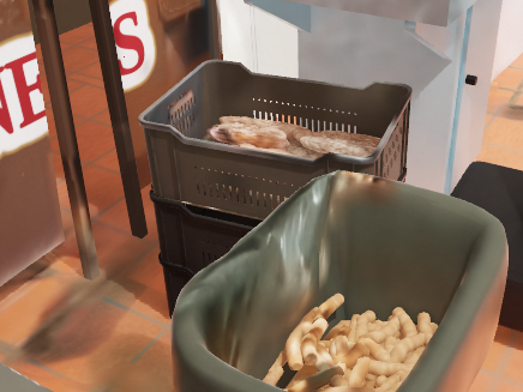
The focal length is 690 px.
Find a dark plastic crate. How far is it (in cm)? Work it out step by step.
Position in the image: (168, 146)
Edges: (142, 127), (406, 161)
Size in pixels = √((406 − 142)² + (161 − 127)²) = 266 px
Real size ≈ 66.9 cm
Distance from the camera = focal length × real size ÷ size in pixels = 690 × 66.9 ÷ 266 = 173.5 cm
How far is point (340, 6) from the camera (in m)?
1.78
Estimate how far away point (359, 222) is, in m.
1.40
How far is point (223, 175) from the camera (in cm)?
166.6
